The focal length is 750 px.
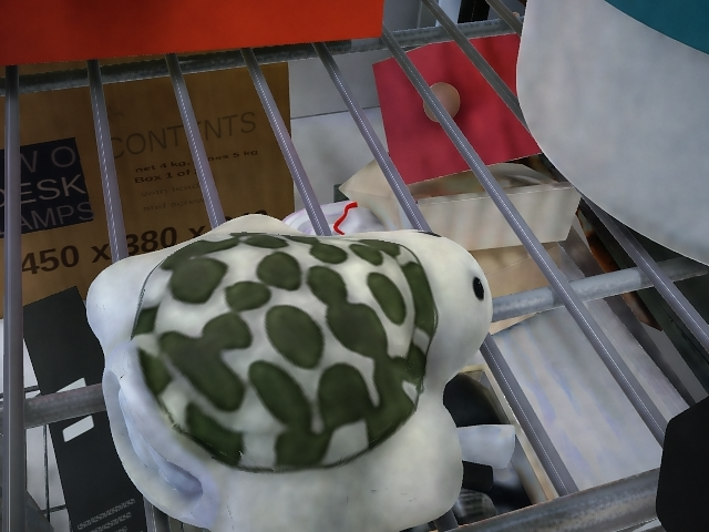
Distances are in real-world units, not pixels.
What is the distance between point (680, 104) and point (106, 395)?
0.103 meters

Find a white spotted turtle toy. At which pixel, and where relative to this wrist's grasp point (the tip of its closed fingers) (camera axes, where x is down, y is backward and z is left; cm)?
[203, 344], offset (-1.1, -1.7, 1.6)

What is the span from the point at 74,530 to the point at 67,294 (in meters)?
0.252

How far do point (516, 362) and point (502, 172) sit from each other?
0.171 m

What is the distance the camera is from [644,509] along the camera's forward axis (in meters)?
0.108

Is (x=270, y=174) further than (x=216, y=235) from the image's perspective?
Yes

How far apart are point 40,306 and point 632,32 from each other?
0.713m

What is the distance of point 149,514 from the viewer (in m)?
0.108

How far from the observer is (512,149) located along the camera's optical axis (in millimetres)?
506

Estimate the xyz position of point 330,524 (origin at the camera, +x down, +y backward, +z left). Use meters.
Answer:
(0.031, -0.089, 0.003)

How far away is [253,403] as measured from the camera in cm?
9.3

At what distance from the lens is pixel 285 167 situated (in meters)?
1.059

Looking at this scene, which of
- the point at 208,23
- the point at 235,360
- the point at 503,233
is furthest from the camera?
the point at 503,233

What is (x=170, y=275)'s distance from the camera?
109 millimetres

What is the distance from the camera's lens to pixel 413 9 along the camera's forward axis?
4.452 feet

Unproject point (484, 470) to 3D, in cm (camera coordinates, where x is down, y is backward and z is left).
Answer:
(13.7, -50.0, -8.7)

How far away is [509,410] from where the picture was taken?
553 millimetres

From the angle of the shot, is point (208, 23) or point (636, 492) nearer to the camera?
point (636, 492)
